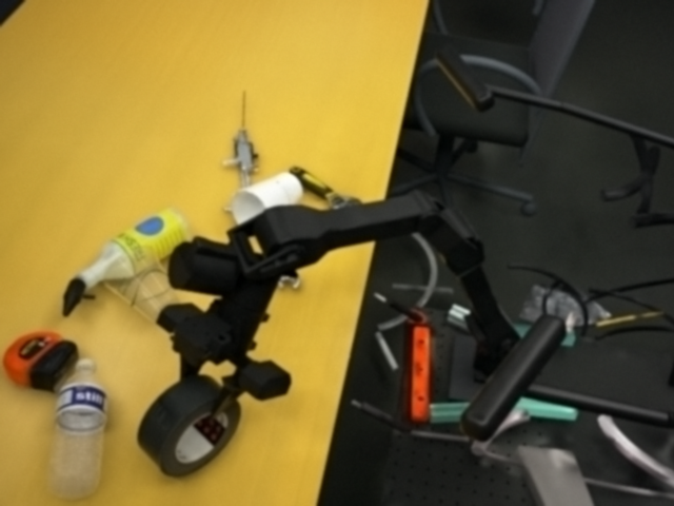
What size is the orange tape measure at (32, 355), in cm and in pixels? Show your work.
Physical size ~ 8.8 cm
Opposite edges: (11, 344), (68, 375)
Size in pixels = sqrt((68 - 11)**2 + (375 - 344)**2) = 65 px
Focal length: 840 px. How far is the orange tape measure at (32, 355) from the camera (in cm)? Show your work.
Distance = focal length * physical size / size in pixels = 840 * 8.8 / 65 = 113.7 cm
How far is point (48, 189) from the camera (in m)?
1.455
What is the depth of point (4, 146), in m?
1.523
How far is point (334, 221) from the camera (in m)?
1.005
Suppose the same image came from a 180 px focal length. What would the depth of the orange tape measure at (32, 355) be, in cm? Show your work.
Distance = focal length * physical size / size in pixels = 180 * 8.8 / 65 = 24.4 cm
